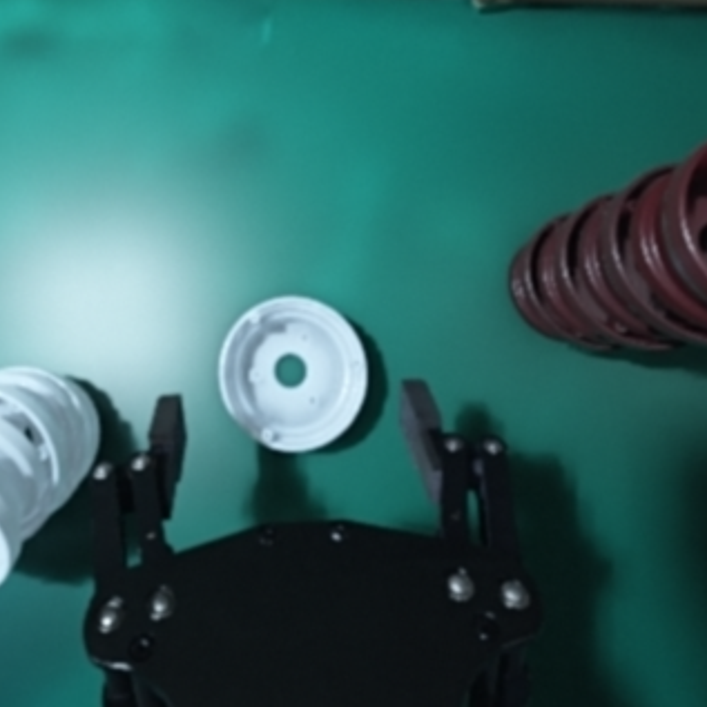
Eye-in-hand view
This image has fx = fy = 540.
Question: I'd like the distance from the camera to point (101, 547).
Answer: Roughly 133mm.

Question: I'd like the distance from the camera to point (420, 623).
Answer: Roughly 125mm.

Question: I'd like the distance from the camera to point (23, 380).
Answer: Roughly 200mm.

Question: I'd like the distance from the camera to point (527, 315).
Answer: Roughly 267mm.

Question: I'd like the distance from the camera to point (61, 427).
Answer: Roughly 205mm.

